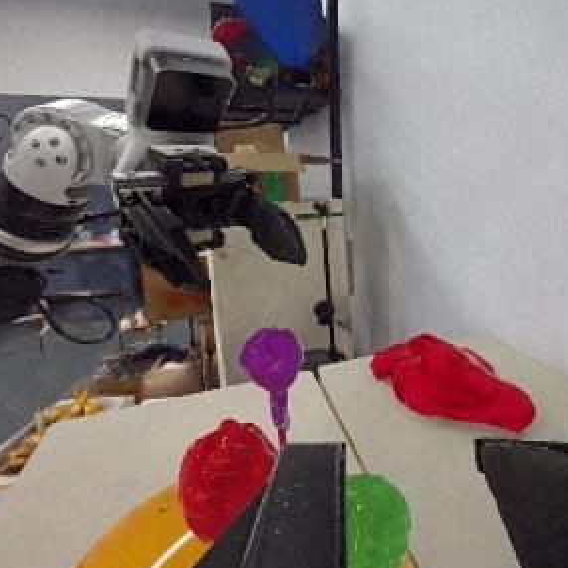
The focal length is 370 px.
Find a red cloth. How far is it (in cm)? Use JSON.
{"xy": [443, 378], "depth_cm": 55.5}
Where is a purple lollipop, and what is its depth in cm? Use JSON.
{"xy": [259, 356], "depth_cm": 15.5}
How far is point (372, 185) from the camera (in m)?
1.358
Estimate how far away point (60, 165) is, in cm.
26.4
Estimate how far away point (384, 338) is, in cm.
135.9
